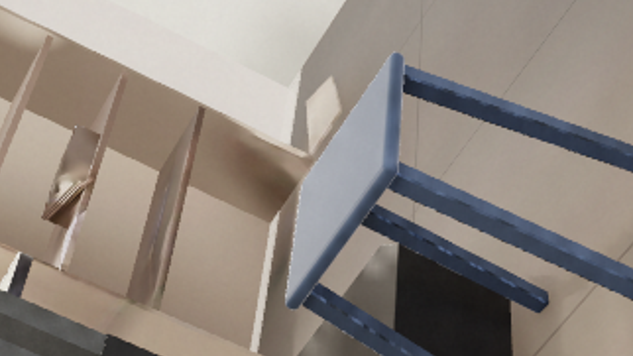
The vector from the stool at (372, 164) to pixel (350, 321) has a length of 24cm.
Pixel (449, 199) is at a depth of 195cm.
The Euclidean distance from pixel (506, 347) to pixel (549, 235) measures 44cm.
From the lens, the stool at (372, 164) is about 198cm away.
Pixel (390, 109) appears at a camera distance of 203cm.
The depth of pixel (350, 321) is 208cm.
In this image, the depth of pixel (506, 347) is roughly 237cm.
